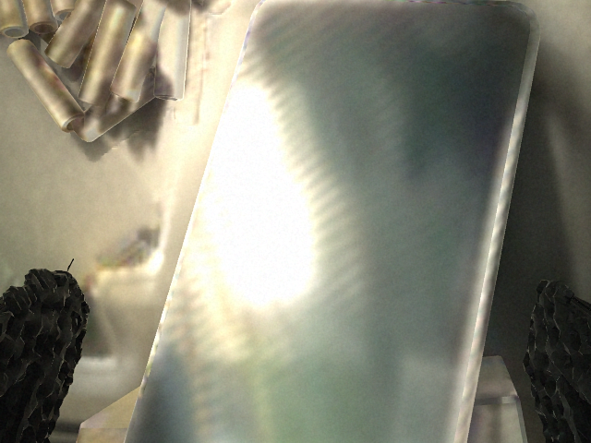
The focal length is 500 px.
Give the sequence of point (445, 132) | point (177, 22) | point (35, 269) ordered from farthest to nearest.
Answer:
point (177, 22)
point (445, 132)
point (35, 269)

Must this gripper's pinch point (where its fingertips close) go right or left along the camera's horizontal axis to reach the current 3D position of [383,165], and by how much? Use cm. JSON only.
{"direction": "right", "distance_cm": 1.9}

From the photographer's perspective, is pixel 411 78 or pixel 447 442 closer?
pixel 447 442

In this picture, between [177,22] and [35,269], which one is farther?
[177,22]

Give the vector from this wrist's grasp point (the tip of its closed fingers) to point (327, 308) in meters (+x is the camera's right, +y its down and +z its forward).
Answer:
(0.006, 0.003, 0.005)

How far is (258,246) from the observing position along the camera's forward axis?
11.6 cm

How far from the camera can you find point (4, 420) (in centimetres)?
8.6

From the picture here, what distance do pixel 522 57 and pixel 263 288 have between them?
0.252 feet

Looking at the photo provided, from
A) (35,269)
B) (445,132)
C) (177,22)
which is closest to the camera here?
(35,269)

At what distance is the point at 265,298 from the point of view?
0.370ft

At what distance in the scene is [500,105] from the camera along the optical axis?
0.359 feet

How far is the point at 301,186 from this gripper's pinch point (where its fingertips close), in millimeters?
28

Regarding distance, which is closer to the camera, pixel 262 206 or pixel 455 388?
pixel 455 388

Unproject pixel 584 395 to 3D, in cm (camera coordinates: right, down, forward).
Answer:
(4.7, 2.8, 8.1)

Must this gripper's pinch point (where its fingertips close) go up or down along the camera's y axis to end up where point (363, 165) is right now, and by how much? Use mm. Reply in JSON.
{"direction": "up", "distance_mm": 29}

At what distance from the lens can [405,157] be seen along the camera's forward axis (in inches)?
4.41

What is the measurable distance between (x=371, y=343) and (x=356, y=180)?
36 mm

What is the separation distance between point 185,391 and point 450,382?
0.06 m

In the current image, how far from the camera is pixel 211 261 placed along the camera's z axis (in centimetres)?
11.8

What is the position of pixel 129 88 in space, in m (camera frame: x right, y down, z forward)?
(-0.047, -0.038, 0.144)

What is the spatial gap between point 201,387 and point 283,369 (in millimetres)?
19

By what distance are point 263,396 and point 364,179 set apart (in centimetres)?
5.2

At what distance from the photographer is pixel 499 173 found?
10.6 cm

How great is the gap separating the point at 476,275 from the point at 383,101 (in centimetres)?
4.5

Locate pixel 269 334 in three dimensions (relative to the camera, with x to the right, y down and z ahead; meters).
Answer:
(-0.006, 0.025, 0.110)

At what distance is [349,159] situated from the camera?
0.12 metres

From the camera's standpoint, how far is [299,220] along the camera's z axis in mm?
115
